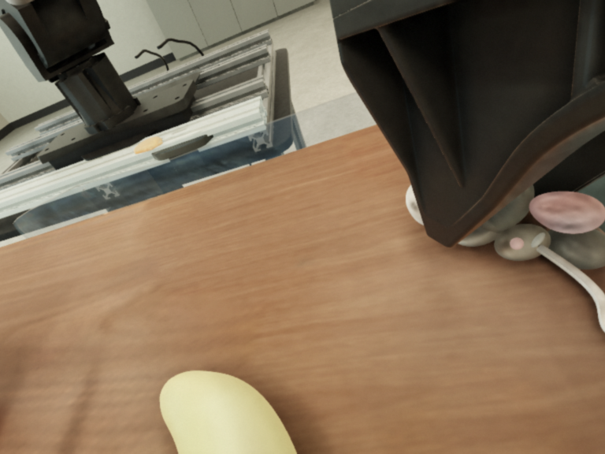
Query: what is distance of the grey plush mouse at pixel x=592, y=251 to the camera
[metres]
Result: 0.111
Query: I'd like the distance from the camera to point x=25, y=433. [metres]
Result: 0.134
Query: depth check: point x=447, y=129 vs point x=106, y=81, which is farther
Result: point x=106, y=81
